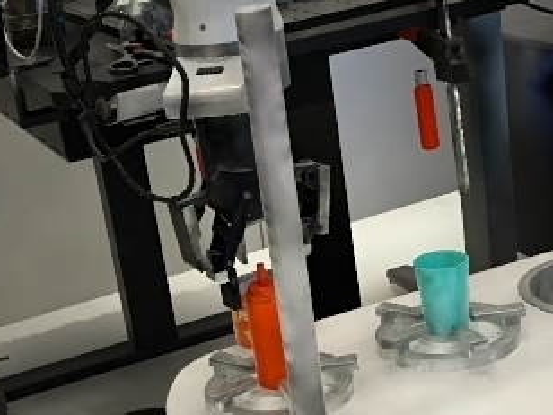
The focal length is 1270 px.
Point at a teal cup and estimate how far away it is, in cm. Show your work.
Pixel: (444, 284)
Endpoints: (440, 249), (440, 337)
Size in pixels = 337 - 249 = 88 px
True size ≈ 8.1 cm
Depth = focal length * true size / size in pixels = 1270 * 8.1 / 88 = 116.9 cm
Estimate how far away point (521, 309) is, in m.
1.140
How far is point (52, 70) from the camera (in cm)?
130.8
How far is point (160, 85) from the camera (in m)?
1.053
